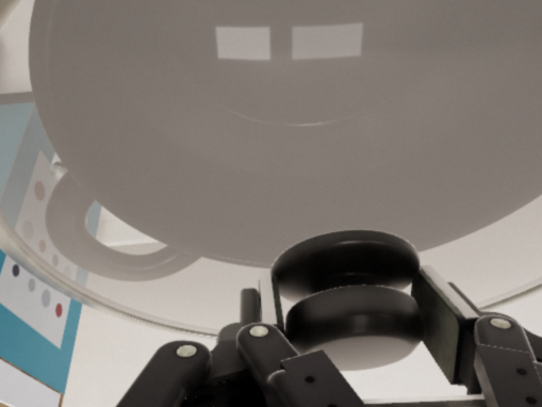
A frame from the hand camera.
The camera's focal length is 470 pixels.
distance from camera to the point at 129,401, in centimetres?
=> The estimated depth of the point at 129,401 from the camera is 9.8 centimeters.
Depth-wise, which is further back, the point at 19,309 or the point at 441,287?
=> Comparing how far the point at 19,309 and the point at 441,287 are from the camera, the farther is the point at 19,309.
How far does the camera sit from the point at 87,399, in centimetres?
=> As far as I can tell, the point at 87,399 is 46.5 centimeters from the camera.
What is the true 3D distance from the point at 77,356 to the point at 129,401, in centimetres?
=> The estimated distance from the point at 129,401 to the point at 77,356 is 44.6 centimeters.
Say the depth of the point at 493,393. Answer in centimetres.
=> In camera coordinates, the point at 493,393 has a depth of 9.3 centimeters.
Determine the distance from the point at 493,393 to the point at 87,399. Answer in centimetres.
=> The point at 493,393 and the point at 87,399 are 46.4 centimeters apart.
